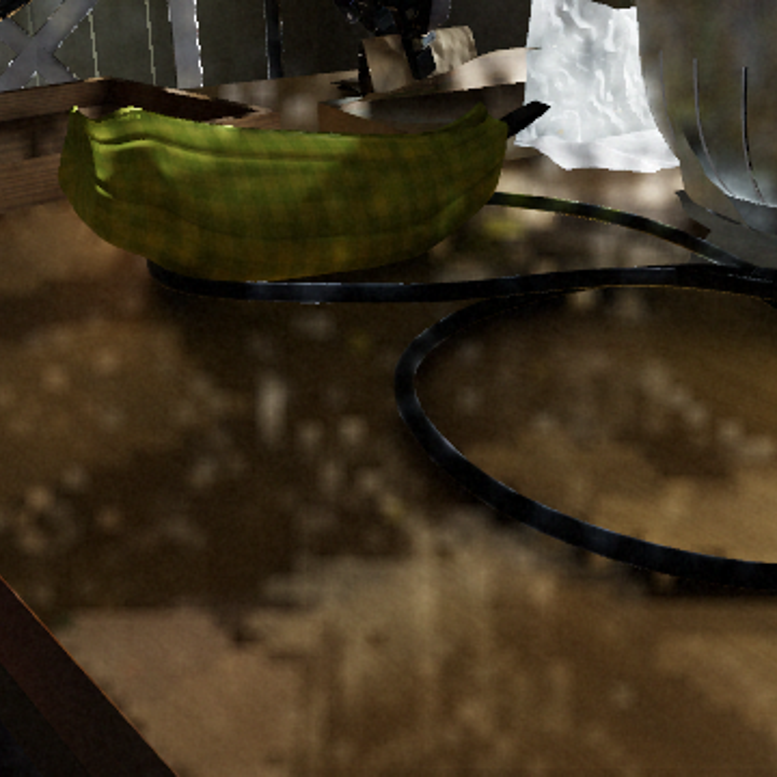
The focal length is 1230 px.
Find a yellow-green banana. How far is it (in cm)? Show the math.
Pixel: (337, 184)
Endpoints: (64, 195), (496, 189)
Span in pixels = √((496 − 64)² + (195 − 189)²) = 432 px
Real span ≈ 20.1 cm
Distance = focal length × real span / span in pixels = 1230 × 20.1 / 432 = 57.2 cm
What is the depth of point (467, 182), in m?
0.598
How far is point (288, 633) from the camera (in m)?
0.309
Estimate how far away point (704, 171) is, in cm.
62.9
